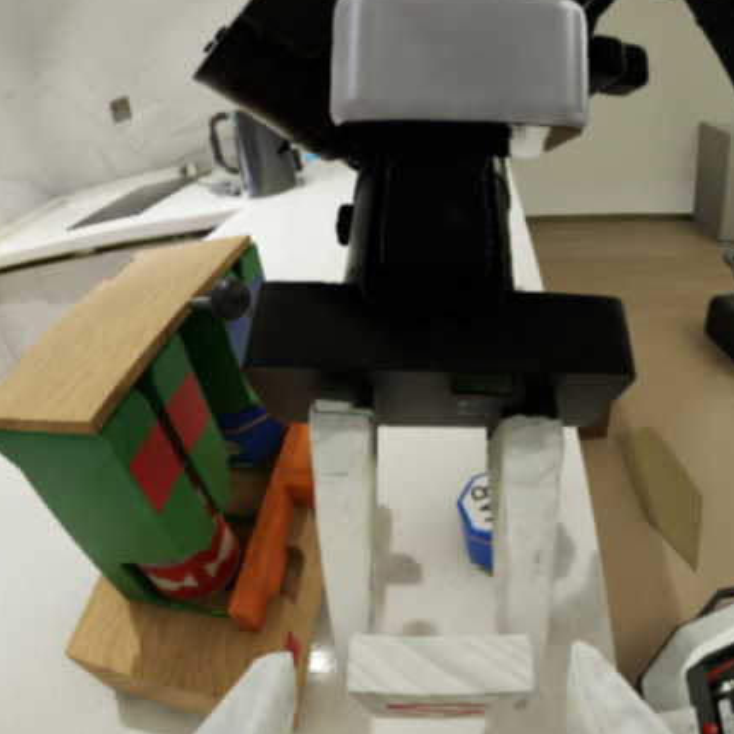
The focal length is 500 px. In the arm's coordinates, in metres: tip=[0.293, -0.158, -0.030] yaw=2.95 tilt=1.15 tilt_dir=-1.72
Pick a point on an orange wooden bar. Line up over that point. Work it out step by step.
Orange wooden bar: pixel (284, 499)
Spot straight below the gripper: (444, 719)
Offset right in the image ≈ -0.090 m
Offset up in the image ≈ 0.135 m
Image right, in the arm's axes = (cos(yaw), sin(yaw)) = (cos(2.95), sin(2.95)) = (-0.982, 0.190)
Image up, in the arm's axes = (-sin(yaw), cos(yaw)) = (-0.190, -0.982)
Move = offset right × image right + offset up × image up = -0.090 × (-0.982, 0.190) + 0.135 × (-0.190, -0.982) = (0.063, -0.150) m
Target = tip + move = (0.293, -0.158) + (0.063, -0.150) = (0.356, -0.308) m
Distance to move = √(0.063² + (-0.150)²) = 0.163 m
Lined up before the move (within 0.02 m)? 0.163 ≥ 0.02, so no
